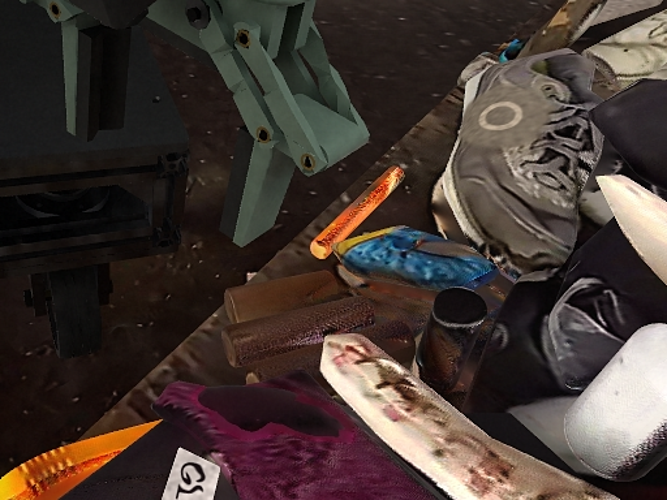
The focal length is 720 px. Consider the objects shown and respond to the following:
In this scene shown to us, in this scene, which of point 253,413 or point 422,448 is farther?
point 253,413

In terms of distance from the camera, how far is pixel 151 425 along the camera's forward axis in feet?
1.106

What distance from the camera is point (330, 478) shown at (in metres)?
0.259

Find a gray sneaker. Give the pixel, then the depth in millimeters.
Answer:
(517, 224), 456 millimeters

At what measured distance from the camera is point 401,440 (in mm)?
263

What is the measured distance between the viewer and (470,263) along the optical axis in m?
0.419

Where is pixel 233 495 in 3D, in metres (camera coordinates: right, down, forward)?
(-0.035, 0.086, 0.251)

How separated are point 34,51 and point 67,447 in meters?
0.447

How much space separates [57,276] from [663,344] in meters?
0.609

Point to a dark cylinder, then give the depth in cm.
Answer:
[463, 311], 37.8 cm

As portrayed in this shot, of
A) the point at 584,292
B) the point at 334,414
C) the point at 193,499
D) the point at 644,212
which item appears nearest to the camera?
the point at 193,499

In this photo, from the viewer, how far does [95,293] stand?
29.79 inches

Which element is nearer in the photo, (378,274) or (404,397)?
(404,397)

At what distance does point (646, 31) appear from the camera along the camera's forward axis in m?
0.630

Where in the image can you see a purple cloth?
[351, 472]

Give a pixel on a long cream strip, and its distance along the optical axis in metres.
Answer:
[351,369], 0.293 metres

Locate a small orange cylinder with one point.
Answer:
[348,227]

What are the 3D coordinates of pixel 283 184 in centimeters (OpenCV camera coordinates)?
(-2.0, -2.6, 28.3)

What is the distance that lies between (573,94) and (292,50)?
1.088 ft

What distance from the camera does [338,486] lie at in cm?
25.7

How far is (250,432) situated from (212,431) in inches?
0.56

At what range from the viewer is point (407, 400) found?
280 mm
